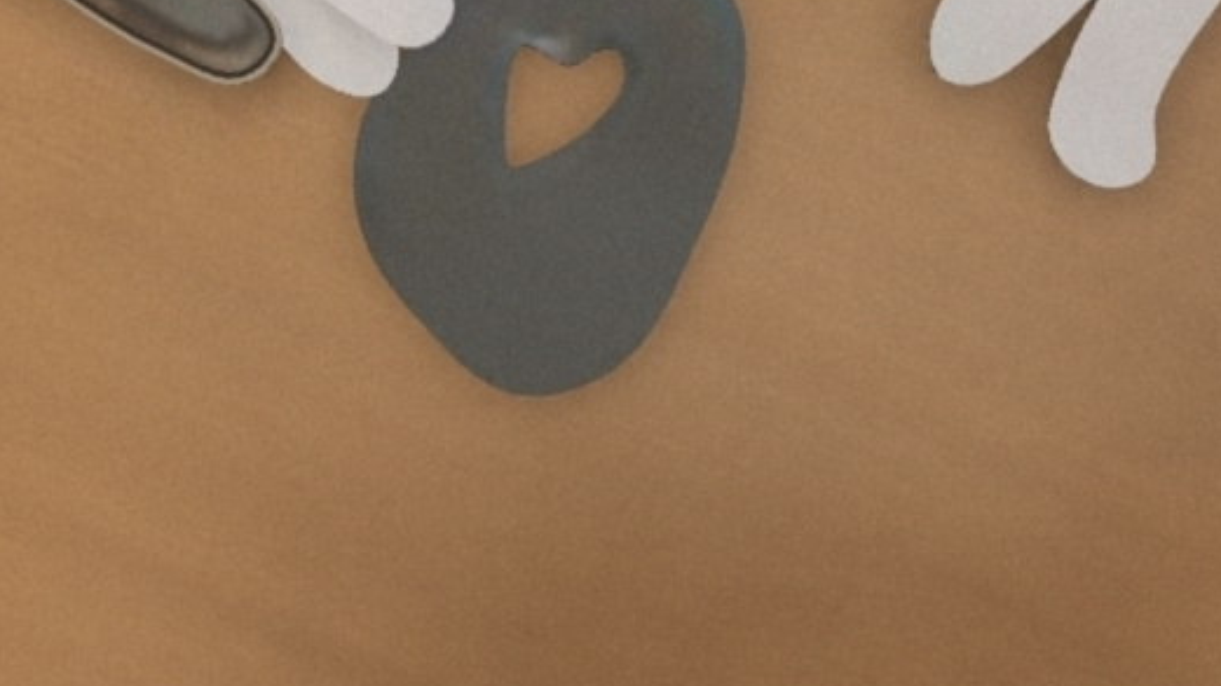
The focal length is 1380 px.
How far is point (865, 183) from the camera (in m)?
0.20
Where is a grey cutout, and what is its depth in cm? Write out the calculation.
Location: (617, 239)
Edges: (419, 48), (695, 240)
Span in the image = √((695 − 419)² + (240 − 48)²) = 336 px
Physical span ≈ 4.8 cm
Distance = focal length × physical span ÷ span in the image = 1380 × 4.8 ÷ 336 = 19.7 cm
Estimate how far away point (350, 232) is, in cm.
20.3
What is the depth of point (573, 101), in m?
0.20
